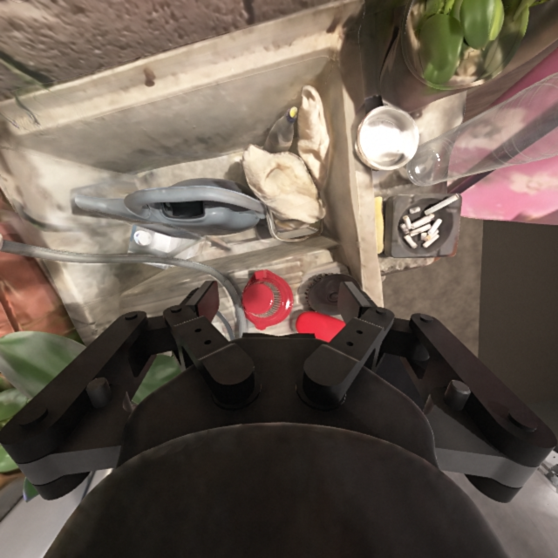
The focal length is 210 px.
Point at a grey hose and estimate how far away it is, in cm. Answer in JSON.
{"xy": [112, 258], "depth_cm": 33.3}
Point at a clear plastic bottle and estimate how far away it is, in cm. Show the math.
Position in the image: (464, 145)
Edge pixels: (477, 115), (505, 167)
Size in pixels = √((505 - 477)² + (167 - 115)²) = 59 px
Physical size ≈ 5.9 cm
Depth = focal length · physical size / size in pixels = 210 · 5.9 / 59 = 21.0 cm
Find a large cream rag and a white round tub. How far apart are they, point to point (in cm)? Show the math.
Large cream rag: at (288, 196), depth ≈ 39.5 cm
White round tub: at (389, 142), depth ≈ 28.8 cm
Difference across the image ≈ 13.8 cm
Depth difference = 39.5 - 28.8 = 10.7 cm
Distance = √(difference across the image² + depth difference²) = √(13.8² + 10.7²) = 17.5 cm
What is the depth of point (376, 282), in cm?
33.4
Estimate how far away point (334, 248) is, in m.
0.402
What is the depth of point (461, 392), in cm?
6.2
